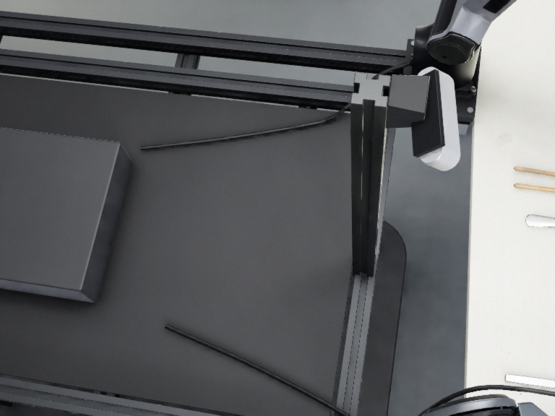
(1) how far away is the metal table knife at (544, 381) from the camera in this shot
Solution: 100.7 centimeters
(2) how far away is the black wire at (268, 372) from the camera in this shot
Solution: 106.2 centimeters
(3) how far away is the metal fork at (535, 219) from the camera in this shot
Solution: 108.7 centimeters
(4) how far away is point (351, 284) from the camera in this shot
Solution: 165.3 centimeters
(5) how far away is point (217, 85) from the camera in this shot
Solution: 121.0 centimeters
(6) how far away is point (66, 245) from the camera in this shot
Solution: 108.9 centimeters
(7) What's the depth of point (371, 282) in this frame?
Solution: 110.7 centimeters
(8) Identify whichever of point (17, 228) and point (381, 272) lies farther from the camera.
Solution: point (381, 272)
